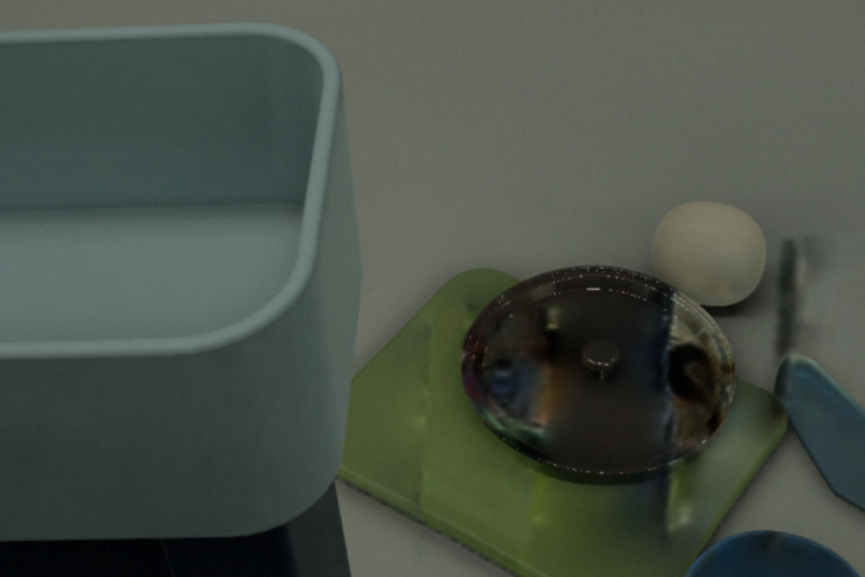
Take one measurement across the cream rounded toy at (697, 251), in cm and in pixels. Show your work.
Actual span ≈ 4.1 cm
Edges: (652, 244), (764, 262)
Span in the image = √((764 - 652)² + (262 - 244)²) = 113 px
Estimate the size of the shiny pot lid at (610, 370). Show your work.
Actual span ≈ 9.7 cm
Edges: (461, 370), (735, 370)
Span in the image = 735 - 461 = 274 px
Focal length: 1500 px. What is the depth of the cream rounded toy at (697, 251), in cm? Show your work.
Distance = focal length · actual span / span in the image = 1500 · 4.1 / 113 = 54.4 cm
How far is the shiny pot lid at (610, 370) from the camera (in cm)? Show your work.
Distance = focal length · actual span / span in the image = 1500 · 9.7 / 274 = 53.1 cm
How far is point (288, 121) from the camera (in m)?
0.176
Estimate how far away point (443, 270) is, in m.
0.596
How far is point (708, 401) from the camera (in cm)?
52.9
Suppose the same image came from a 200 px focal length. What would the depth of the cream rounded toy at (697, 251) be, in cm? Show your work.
Distance = focal length · actual span / span in the image = 200 · 4.1 / 113 = 7.3 cm
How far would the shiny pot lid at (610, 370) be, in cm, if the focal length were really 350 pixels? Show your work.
Distance = focal length · actual span / span in the image = 350 · 9.7 / 274 = 12.4 cm
